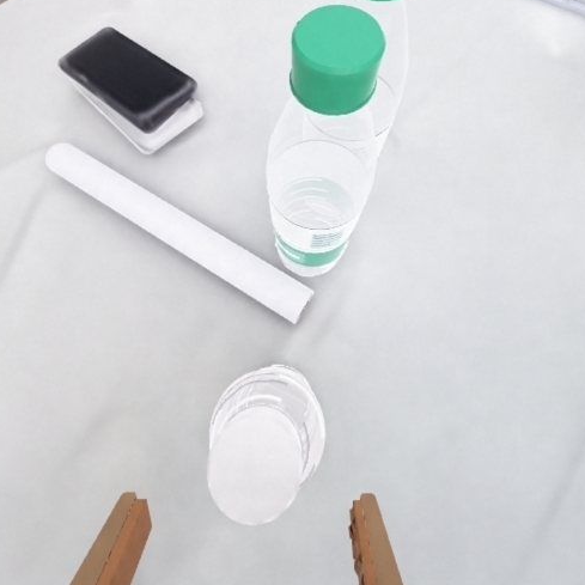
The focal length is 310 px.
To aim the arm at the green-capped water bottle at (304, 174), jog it 1.8cm to the right and 8.9cm up.
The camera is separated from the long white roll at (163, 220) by 29.1cm.
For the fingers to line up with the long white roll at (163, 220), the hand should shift 10.9cm to the left.
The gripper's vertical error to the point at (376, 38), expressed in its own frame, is 13.6cm up.
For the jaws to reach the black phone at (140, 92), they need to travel 15.6cm to the left, 16.0cm up and 31.9cm forward.
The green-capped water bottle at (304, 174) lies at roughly 14.8cm from the camera.
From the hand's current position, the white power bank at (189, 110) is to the left.
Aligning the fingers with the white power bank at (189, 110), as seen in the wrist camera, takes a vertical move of 14.2cm up.
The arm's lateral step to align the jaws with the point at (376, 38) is 4.1cm to the right.
